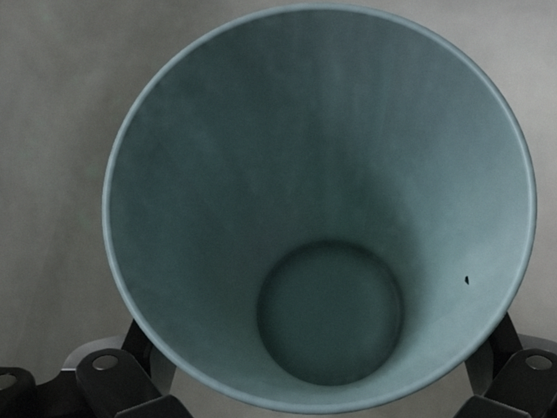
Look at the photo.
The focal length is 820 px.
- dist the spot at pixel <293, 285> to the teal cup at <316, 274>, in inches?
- 0.4 inches
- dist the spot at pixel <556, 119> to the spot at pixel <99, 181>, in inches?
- 7.4 inches
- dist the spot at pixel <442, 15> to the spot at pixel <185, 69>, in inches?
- 7.2 inches
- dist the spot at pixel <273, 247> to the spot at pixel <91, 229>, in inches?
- 3.3 inches
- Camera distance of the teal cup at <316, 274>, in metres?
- 0.291 metres
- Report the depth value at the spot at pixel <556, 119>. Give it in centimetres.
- 33.4 centimetres
